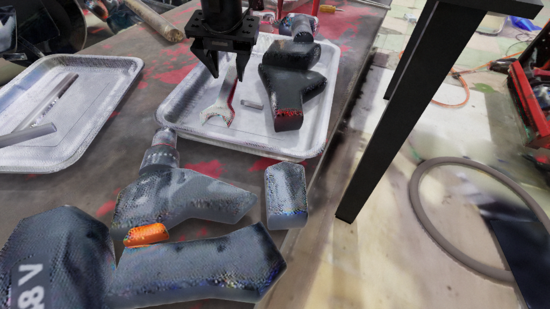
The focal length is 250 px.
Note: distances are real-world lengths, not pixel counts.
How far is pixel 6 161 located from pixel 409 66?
59.3 centimetres

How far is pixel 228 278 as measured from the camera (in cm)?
20.3

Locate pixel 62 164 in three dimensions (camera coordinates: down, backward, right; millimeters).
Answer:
(13, -314, -271)

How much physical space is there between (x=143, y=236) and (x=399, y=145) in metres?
0.455

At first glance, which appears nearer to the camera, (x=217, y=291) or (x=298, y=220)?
(x=217, y=291)

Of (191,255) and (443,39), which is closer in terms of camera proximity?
(191,255)

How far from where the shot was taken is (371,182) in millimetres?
584

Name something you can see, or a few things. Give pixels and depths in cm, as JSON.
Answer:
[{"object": "black cordless driver", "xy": [308, 25], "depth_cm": 49.3}, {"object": "grey rubber ring", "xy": [493, 273], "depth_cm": 65.3}, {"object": "silver combination wrench", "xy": [218, 110], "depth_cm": 40.6}, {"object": "metal pipe", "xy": [151, 20], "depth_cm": 60.0}, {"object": "grey drill", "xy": [159, 184], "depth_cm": 27.1}]

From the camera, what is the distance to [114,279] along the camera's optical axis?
0.197m

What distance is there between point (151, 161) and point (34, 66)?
38.7 centimetres

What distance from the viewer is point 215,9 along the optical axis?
0.320 metres

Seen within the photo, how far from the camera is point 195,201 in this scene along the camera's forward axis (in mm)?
260

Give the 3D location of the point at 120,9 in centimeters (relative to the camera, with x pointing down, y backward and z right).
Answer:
(-87.5, -149.2, -93.7)

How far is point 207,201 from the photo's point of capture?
0.258 m

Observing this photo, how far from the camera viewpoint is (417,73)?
0.383 metres

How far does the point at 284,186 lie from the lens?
0.287m

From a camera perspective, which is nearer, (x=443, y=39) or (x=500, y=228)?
(x=443, y=39)

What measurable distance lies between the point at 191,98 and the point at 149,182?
7.73 inches
